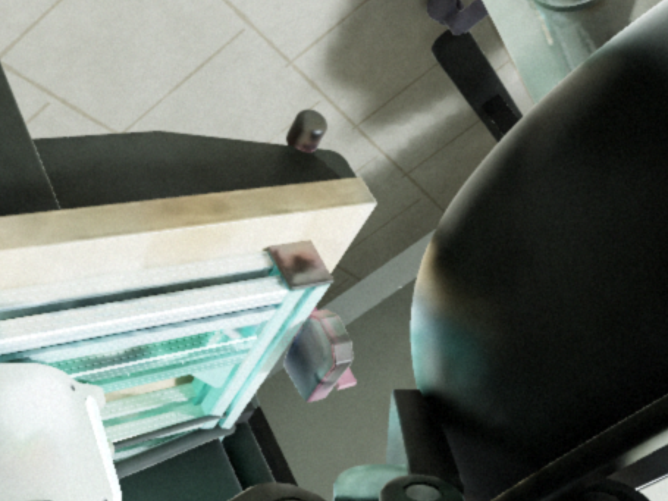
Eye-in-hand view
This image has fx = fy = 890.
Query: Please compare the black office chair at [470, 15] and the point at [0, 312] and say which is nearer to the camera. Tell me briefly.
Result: Looks like the point at [0, 312].
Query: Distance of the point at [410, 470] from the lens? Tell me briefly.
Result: It's roughly 136mm from the lens.
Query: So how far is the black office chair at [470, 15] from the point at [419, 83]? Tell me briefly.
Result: The distance is about 278mm.
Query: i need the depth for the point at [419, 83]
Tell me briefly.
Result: 1882mm, roughly.
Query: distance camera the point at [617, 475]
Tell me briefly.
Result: Roughly 226mm.
